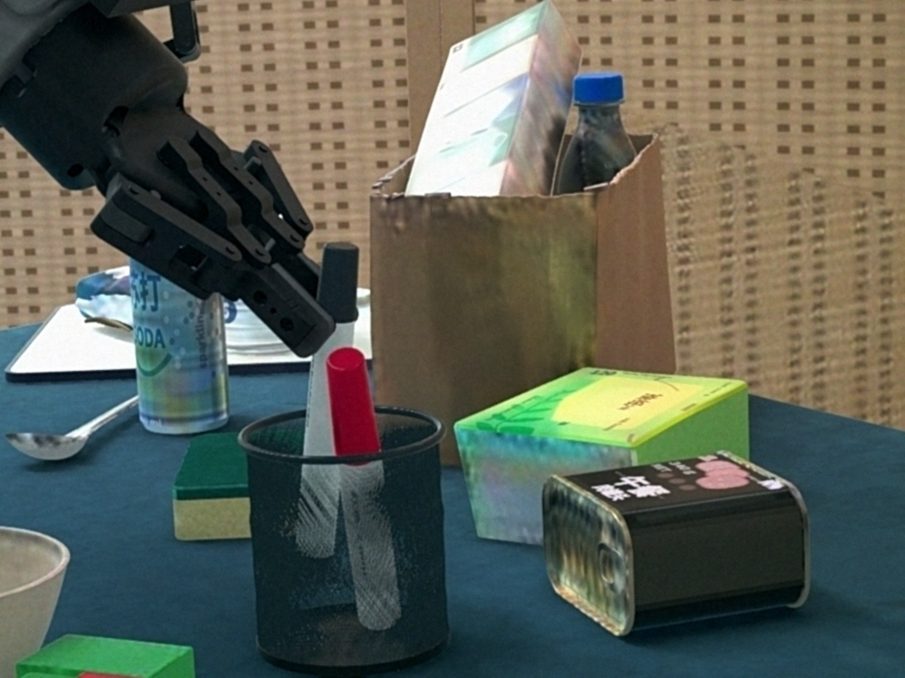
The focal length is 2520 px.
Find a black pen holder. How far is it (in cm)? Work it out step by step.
Location: (319, 644)
Endpoints: (252, 546), (444, 536)
Size in the image = √((444 - 252)² + (546 - 536)²) = 192 px
Real size ≈ 8.2 cm
Distance = focal length × real size / size in the image = 2520 × 8.2 / 192 = 107.6 cm
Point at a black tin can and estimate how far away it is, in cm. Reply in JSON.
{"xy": [694, 530], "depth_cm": 108.2}
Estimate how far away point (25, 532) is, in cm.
110.2
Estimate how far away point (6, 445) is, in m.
1.481
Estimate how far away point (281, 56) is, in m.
2.359
